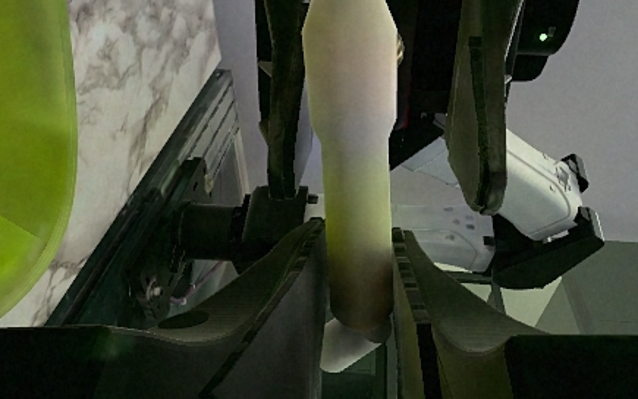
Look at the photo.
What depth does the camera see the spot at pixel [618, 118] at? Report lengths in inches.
It's 27.6 in away.
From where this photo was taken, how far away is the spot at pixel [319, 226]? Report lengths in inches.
I'd estimate 5.3 in.
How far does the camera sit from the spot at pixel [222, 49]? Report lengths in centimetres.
The depth is 71.7 cm.
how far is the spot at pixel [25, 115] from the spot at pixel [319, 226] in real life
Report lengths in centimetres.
Approximately 16.4 cm.
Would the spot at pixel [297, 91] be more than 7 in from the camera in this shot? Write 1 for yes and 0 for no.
0
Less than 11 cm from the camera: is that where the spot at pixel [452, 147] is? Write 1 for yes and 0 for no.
0
